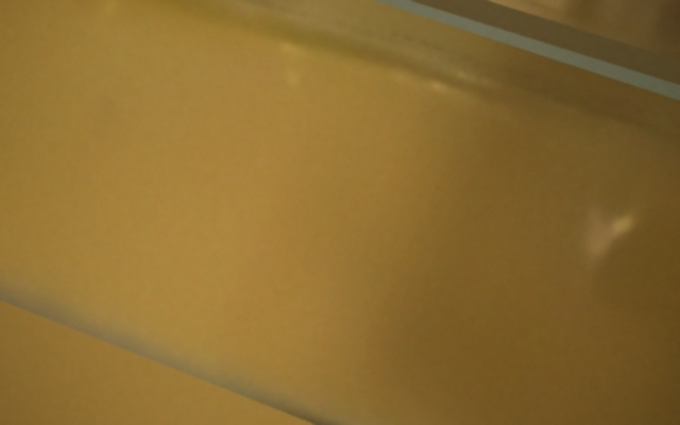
Camera-to-pixel (412, 92) range (millimeters)? Tell me briefly.
Seen from the camera, pixel (412, 92) lies at a depth of 898 mm.
Range to pixel (601, 172) (millimeters)? Tell me briefly.
Pixel (601, 172) appears at a camera distance of 880 mm.
What is the distance between the camera and pixel (14, 283) (millimeters)? Tell me briefly.
The depth of pixel (14, 283) is 873 mm.
I want to know how far pixel (601, 172) is from pixel (196, 14). Measure in millimeters. Tell me briefly.
The real-world distance between pixel (601, 172) and pixel (196, 14) is approximately 166 mm.
